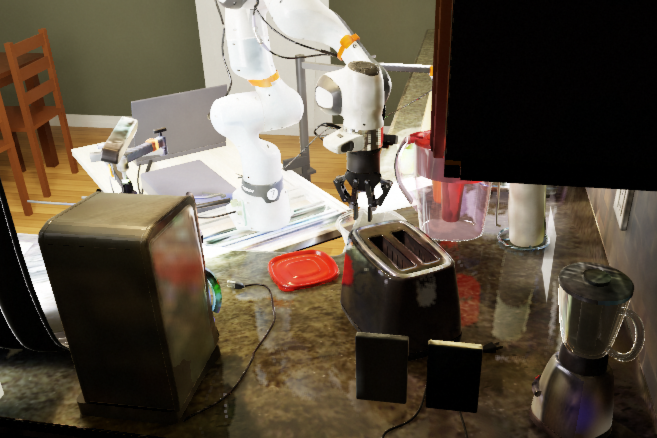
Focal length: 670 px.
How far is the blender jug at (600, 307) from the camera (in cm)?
102.7
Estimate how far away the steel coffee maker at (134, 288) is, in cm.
114.6
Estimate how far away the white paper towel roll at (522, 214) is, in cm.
161.9
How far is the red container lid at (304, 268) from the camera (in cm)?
163.4
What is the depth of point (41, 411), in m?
1.204
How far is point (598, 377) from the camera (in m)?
1.049
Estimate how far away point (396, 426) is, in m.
1.142
